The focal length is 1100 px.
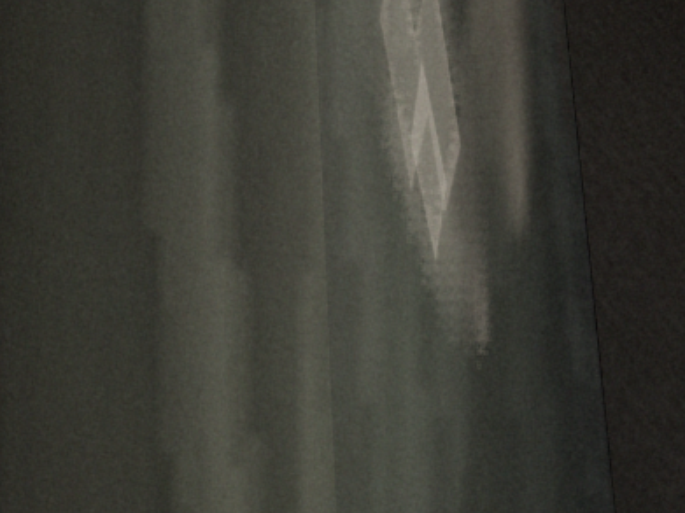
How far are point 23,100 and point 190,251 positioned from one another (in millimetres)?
18

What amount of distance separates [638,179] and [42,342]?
0.137 meters

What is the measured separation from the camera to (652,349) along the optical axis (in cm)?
18.4

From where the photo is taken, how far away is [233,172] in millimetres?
76

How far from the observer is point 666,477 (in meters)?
0.180

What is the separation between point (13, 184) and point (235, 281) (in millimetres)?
19

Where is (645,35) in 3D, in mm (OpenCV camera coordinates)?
(53, -39, 200)

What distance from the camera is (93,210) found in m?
0.076

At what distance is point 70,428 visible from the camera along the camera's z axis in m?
0.073

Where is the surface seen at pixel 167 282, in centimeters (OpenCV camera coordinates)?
(-1.2, 0.2, 7.4)

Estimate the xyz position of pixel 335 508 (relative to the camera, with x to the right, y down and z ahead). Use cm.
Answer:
(-0.1, 1.6, 7.2)

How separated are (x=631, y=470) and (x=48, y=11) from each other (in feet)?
0.419

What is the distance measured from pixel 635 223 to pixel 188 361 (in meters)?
0.130

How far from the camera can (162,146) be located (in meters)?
0.076

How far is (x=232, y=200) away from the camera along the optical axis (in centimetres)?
7.6

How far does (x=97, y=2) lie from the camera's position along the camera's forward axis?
0.261 ft

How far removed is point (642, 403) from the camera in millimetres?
181
